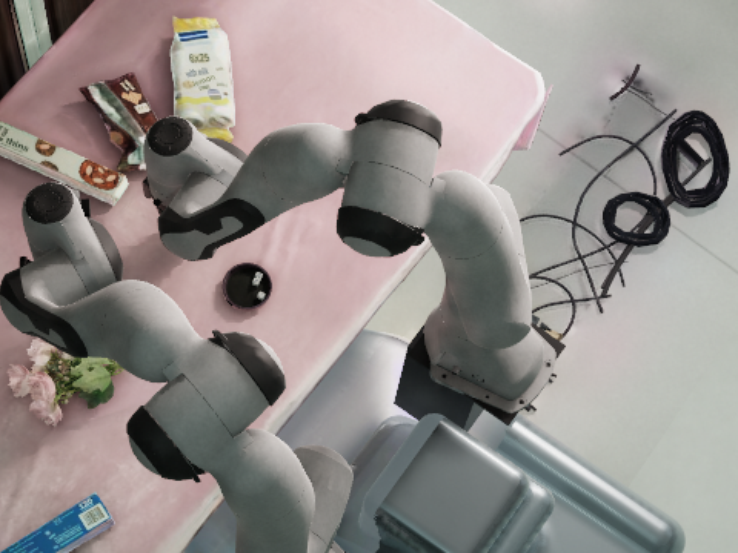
The estimated depth of the dish near x=240, y=300 from the camera is 3.06m.
The z-distance from the camera to the blue biscuit box near x=68, y=533 is 2.87m.
Along the camera's viewing axis, the point at x=299, y=524 is 2.45m out.
When the point at x=157, y=496 and the point at x=136, y=294 are compared by distance to the camera, the closer is the point at x=136, y=294.
